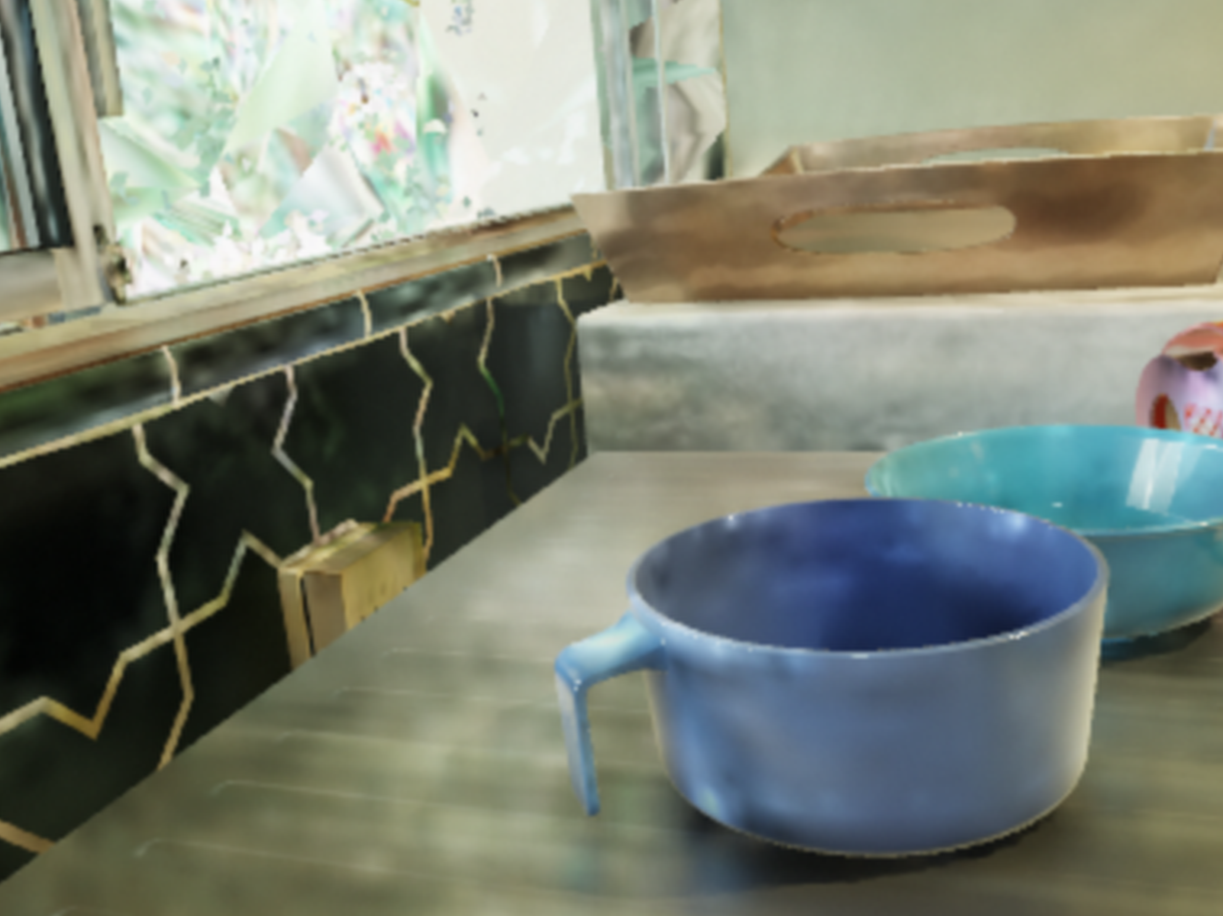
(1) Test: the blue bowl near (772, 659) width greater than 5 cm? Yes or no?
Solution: Yes.
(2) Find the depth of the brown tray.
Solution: About 63.1 cm.
